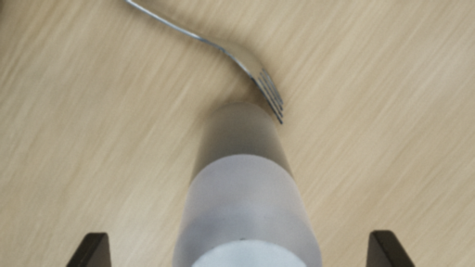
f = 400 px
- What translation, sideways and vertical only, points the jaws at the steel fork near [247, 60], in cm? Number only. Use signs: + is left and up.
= [-0.5, 5.2]
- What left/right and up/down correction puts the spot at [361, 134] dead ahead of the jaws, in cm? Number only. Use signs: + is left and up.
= [-7.9, 0.4]
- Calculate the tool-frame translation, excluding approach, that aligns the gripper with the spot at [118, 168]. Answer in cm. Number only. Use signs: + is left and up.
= [7.9, -1.9]
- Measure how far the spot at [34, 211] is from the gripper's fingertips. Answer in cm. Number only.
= 18.8
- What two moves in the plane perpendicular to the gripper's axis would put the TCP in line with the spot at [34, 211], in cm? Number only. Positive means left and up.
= [13.8, -5.1]
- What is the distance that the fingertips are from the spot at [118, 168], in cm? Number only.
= 14.2
